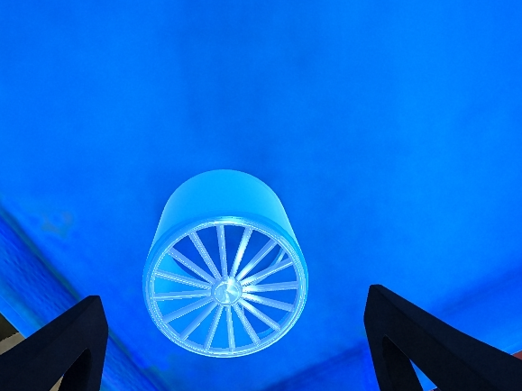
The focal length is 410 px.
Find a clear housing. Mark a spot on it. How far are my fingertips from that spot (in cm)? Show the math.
Where the fingertips would meet: pixel (236, 306), depth ≈ 11.9 cm
Clear housing: pixel (237, 202), depth ≈ 13.1 cm
Forward = object depth - fingertip depth = 13.1 - 11.9 = 1.2 cm
Right of the fingertips ≈ 0.0 cm
Down from the fingertips ≈ -3.1 cm
Distance = √(forward² + right² + down²) = √(1.2² + 0.0² + (-3.1)²) = 3.3 cm
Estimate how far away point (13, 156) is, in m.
0.163
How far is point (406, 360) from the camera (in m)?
0.106
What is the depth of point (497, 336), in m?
0.180
